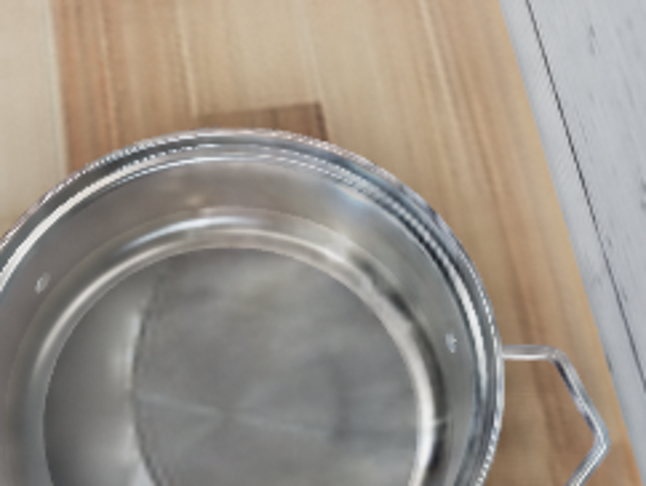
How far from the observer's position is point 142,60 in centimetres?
24.7

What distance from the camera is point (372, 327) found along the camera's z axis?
22.1 centimetres

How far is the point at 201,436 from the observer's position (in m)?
0.207

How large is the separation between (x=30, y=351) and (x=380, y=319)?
7.3 cm

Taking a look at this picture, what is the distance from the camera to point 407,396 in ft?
0.705

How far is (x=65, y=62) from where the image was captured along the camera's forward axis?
24.5cm

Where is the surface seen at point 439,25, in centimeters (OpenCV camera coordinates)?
(2.8, -5.2, 25.9)

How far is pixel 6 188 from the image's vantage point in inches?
9.01

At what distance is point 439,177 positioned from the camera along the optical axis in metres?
0.240

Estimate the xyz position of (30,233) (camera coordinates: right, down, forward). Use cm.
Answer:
(-5.5, -0.2, 19.5)

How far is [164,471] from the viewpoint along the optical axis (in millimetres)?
203

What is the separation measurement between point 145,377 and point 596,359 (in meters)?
0.094

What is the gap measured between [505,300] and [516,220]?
0.020 metres
